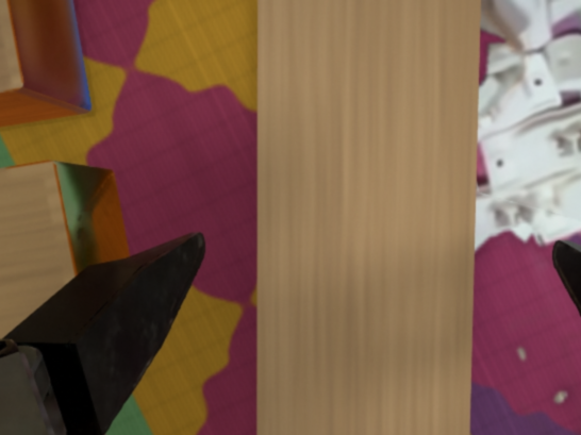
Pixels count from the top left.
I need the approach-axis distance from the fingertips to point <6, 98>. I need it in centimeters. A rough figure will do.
Around 3 cm to go.
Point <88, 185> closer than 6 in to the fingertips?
Yep
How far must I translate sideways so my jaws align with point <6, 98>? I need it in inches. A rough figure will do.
5 in to the left to line up with point <6, 98>.
